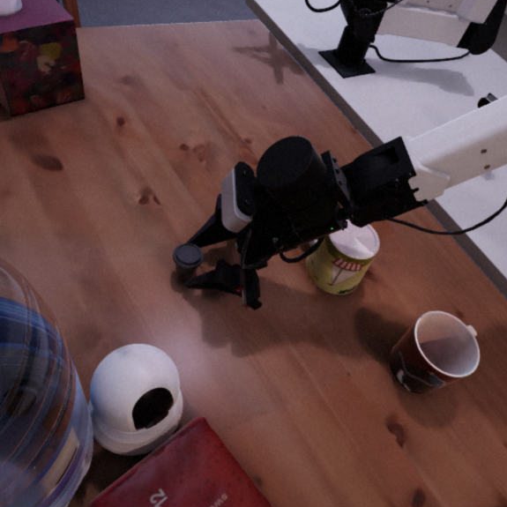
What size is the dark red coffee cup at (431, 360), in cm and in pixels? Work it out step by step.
Real span ~ 10.5 cm
Opposite edges: (407, 389), (464, 323)
Span in the image = sqrt((464 - 407)**2 + (389 - 323)**2) = 87 px
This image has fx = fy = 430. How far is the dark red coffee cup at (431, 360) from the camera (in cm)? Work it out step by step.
Depth = focal length * real span / span in the image = 430 * 10.5 / 87 = 51.9 cm
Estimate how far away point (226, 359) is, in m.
0.500
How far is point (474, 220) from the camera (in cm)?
73.4
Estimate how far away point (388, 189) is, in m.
0.422
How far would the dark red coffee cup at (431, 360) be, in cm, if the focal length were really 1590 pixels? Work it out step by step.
Depth = focal length * real span / span in the image = 1590 * 10.5 / 87 = 191.9 cm
